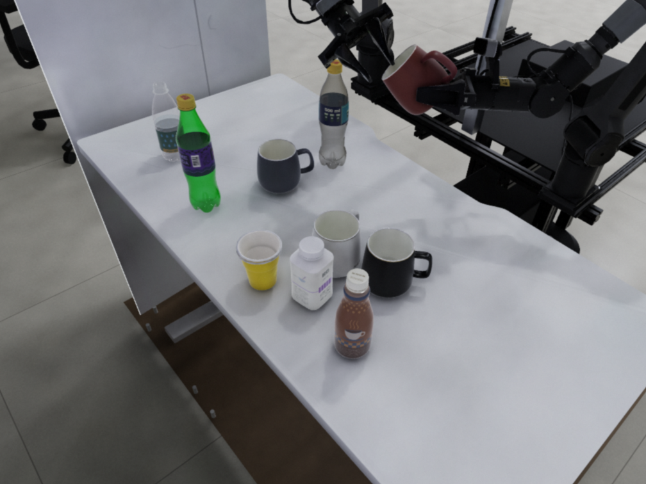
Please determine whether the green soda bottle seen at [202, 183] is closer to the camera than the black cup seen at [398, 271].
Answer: No
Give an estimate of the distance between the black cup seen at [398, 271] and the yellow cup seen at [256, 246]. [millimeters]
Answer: Around 249 millimeters
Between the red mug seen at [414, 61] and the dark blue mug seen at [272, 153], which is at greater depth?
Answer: The dark blue mug
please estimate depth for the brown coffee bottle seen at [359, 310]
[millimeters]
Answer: Around 709 millimeters
